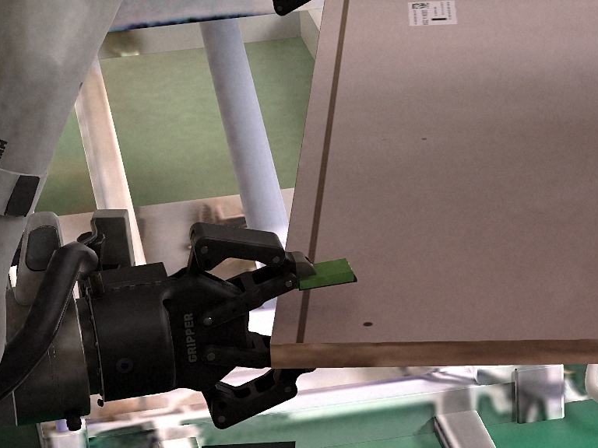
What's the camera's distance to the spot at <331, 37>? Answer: 7.4 feet
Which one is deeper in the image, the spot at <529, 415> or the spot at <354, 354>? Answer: the spot at <529, 415>
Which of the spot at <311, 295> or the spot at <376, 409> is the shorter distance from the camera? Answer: the spot at <311, 295>
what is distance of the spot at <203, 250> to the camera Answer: 5.7 feet
